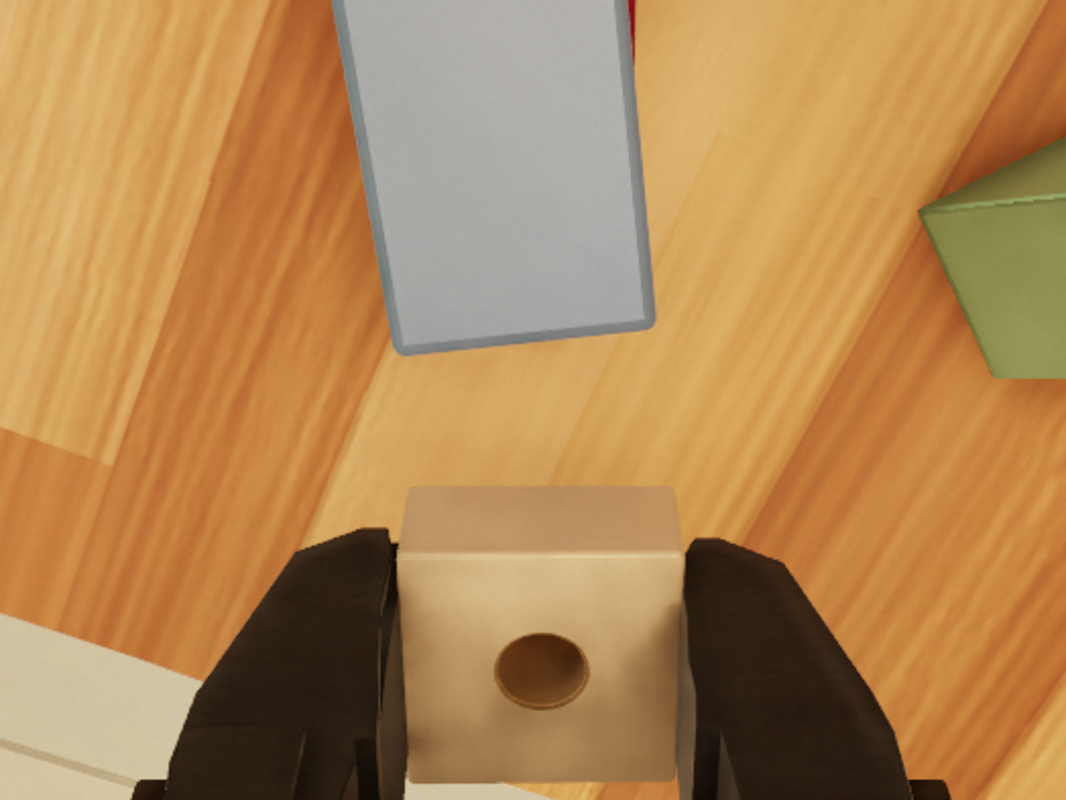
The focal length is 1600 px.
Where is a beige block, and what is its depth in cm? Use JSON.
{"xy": [580, 570], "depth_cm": 16.1}
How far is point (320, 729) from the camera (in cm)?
13.9
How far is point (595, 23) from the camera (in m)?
0.148
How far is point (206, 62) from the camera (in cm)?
20.8
